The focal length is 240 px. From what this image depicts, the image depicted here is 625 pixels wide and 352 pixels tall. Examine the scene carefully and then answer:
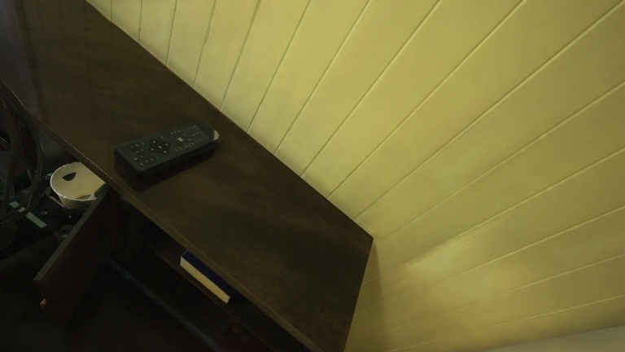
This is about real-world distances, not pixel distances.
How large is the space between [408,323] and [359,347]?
0.880 feet

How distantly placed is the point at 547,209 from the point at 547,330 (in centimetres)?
32.2

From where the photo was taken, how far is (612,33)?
289 millimetres

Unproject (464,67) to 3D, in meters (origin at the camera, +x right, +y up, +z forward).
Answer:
(0.228, 0.163, 0.359)

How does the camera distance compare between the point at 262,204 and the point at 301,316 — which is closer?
the point at 301,316

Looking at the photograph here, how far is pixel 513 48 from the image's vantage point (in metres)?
0.33

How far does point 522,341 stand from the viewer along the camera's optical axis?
1.846 ft

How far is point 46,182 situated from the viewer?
0.42m

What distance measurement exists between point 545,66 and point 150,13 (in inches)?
28.62

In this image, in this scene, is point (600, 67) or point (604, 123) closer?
point (600, 67)

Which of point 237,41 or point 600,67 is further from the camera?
point 237,41

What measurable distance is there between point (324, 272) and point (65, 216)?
0.45 m

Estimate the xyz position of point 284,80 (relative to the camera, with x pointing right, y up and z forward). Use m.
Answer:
(-0.056, 0.191, 0.476)

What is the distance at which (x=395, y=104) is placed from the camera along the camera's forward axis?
420 millimetres

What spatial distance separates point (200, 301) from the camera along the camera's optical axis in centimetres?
51.3

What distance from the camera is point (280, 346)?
420mm

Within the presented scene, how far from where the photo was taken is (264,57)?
0.47 m
